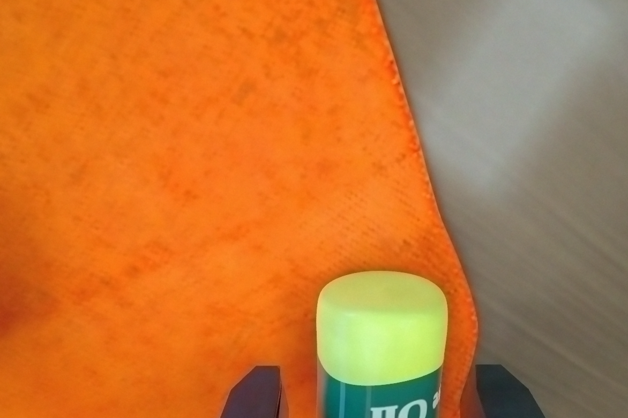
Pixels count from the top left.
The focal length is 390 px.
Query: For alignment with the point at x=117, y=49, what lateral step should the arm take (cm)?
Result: Relative to the jaws, the side-to-side position of the point at x=117, y=49 is 6.2 centimeters to the left.
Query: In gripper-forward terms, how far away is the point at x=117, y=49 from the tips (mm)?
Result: The axial distance from the jaws to the point at x=117, y=49 is 39 millimeters.
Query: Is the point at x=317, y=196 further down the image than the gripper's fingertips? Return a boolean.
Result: False.
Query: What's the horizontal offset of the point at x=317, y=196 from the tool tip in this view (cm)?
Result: The lateral move that lines the hand up with the point at x=317, y=196 is 1.6 centimeters to the left.
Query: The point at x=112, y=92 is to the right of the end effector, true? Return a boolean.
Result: False
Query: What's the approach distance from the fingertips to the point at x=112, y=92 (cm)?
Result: Along the tool axis, the point at x=112, y=92 sits beyond the tool tip by 3.6 centimeters.
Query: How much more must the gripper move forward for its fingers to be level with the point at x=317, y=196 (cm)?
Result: The approach-axis offset between the TCP and the point at x=317, y=196 is 3.0 centimeters.
